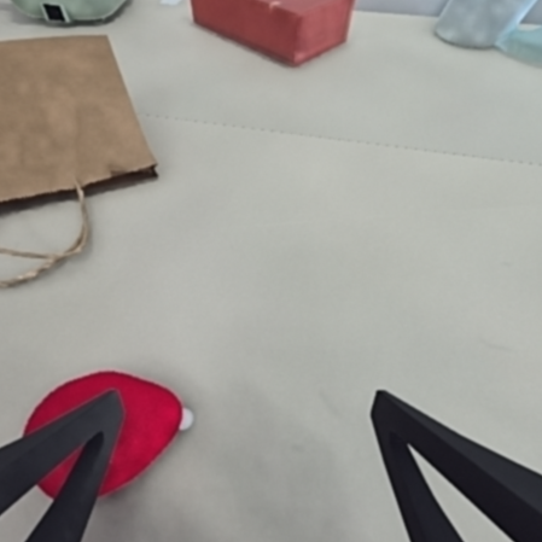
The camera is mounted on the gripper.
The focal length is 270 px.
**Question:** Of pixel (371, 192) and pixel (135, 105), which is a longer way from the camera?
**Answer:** pixel (135, 105)

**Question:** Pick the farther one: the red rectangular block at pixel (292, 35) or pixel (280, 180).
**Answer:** the red rectangular block at pixel (292, 35)

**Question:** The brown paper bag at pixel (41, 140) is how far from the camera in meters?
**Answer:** 0.251 meters

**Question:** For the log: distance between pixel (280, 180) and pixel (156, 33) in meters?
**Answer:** 0.409 meters

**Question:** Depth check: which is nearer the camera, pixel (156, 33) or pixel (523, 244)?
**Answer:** pixel (523, 244)

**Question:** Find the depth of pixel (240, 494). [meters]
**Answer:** 0.125 meters

